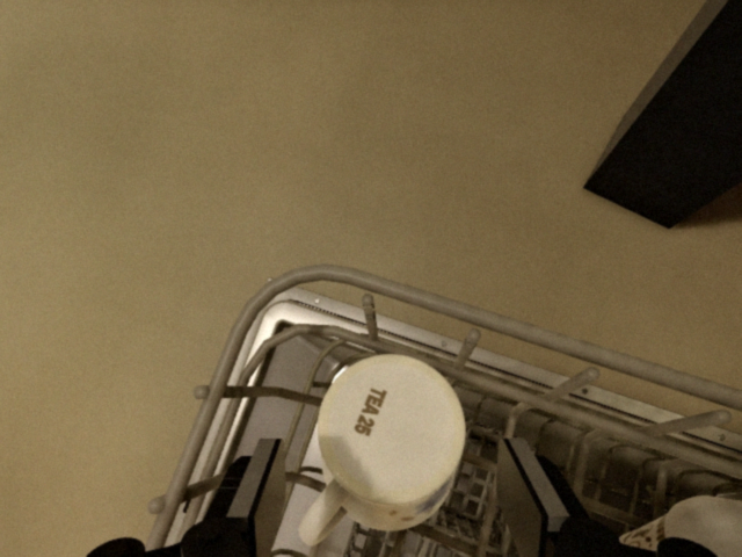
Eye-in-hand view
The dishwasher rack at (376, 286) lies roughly two inches from the fingertips.
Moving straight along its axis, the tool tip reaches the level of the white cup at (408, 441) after one inch.
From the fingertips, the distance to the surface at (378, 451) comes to one inch.
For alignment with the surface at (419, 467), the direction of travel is right.
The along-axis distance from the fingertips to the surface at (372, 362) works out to two inches.
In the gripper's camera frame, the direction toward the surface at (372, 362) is up.
